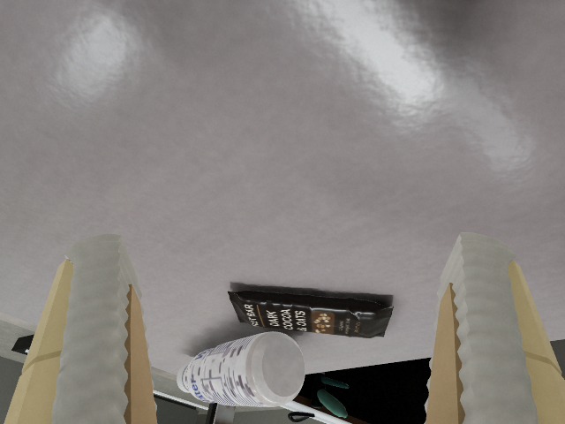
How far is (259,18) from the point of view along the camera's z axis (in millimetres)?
144

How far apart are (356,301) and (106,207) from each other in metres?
0.196

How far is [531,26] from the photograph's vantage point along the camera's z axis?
0.134 m

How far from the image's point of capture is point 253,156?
202mm

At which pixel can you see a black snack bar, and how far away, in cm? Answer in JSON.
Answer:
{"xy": [329, 311], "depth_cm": 30.5}

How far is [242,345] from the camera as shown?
36.8 centimetres

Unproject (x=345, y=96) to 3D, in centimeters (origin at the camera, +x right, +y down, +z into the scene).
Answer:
(2.7, -5.0, 16.6)

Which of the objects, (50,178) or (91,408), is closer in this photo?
(91,408)

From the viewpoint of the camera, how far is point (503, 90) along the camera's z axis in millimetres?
154

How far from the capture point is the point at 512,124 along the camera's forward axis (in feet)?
0.542

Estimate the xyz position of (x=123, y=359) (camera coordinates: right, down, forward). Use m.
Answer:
(-0.037, 0.034, 0.088)

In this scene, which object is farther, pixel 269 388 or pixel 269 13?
pixel 269 388

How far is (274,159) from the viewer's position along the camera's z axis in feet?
0.660

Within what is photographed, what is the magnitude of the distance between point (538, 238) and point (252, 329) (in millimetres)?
273

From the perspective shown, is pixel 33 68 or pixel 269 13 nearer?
pixel 269 13

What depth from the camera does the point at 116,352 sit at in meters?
0.085

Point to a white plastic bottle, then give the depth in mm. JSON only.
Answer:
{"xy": [268, 359], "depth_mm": 349}

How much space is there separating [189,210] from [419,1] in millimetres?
173

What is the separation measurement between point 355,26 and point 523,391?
12.5cm
